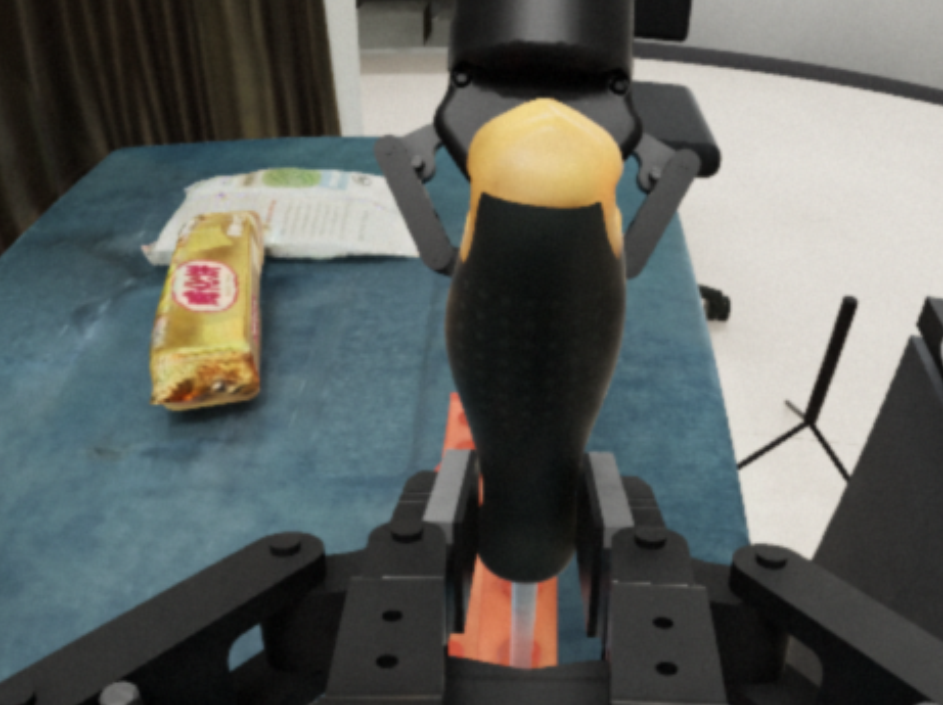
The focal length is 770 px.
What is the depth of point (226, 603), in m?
0.097
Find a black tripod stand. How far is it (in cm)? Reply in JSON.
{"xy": [837, 336], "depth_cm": 115.1}
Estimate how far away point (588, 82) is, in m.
0.280
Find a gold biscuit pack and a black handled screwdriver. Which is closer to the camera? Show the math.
Gold biscuit pack: pixel (219, 301), depth ≈ 41.9 cm
Black handled screwdriver: pixel (561, 229), depth ≈ 10.1 cm
Comparison: 10.1 < 41.9
Closer: black handled screwdriver
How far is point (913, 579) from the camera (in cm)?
47.9
